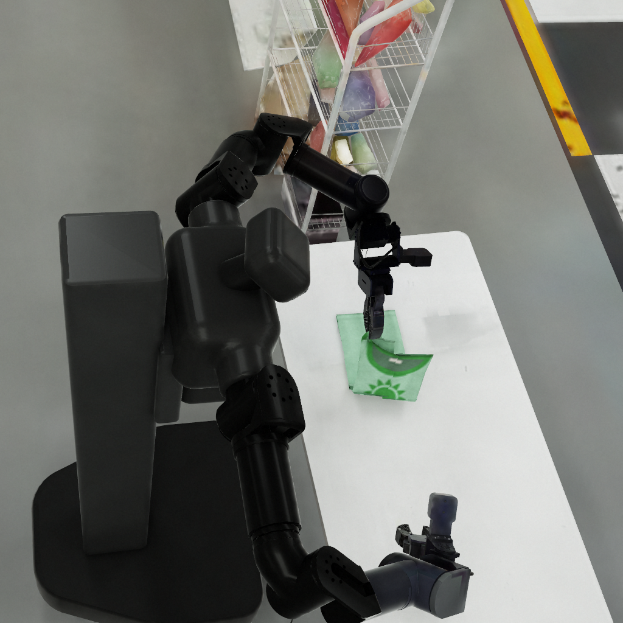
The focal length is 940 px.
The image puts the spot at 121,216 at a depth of 1.53 m.
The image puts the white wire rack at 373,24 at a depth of 2.56 m.
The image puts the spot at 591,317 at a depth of 3.51 m.
